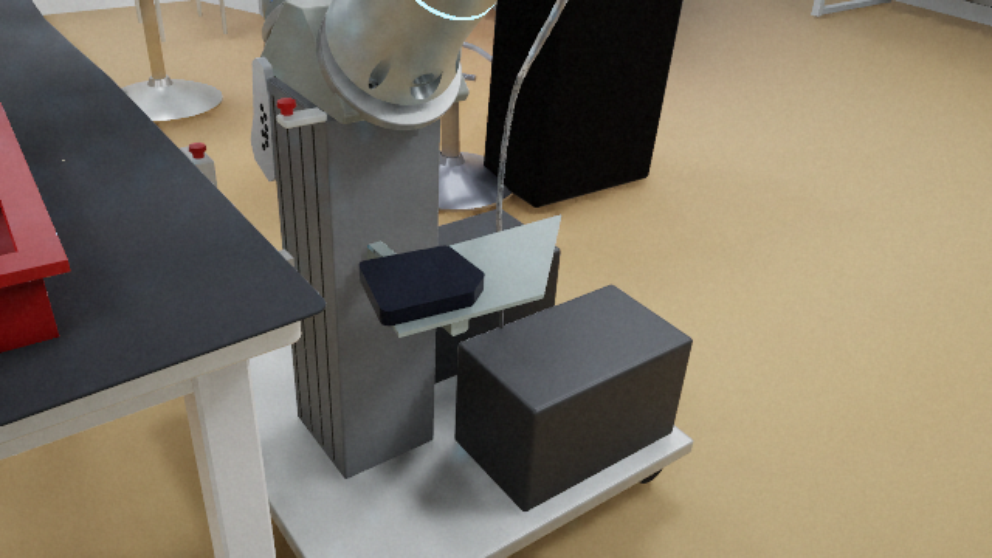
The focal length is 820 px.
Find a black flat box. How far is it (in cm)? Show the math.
Pixel: (394, 281)
Edge pixels: (367, 295), (483, 272)
Span in pixels = sqrt((483 - 367)^2 + (295 - 272)^2) = 118 px
Real span ≈ 14.1 cm
Depth = focal length * real span / span in pixels = 820 * 14.1 / 118 = 98.0 cm
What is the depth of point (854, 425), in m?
1.596
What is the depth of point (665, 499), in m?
1.408
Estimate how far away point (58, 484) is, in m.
1.365
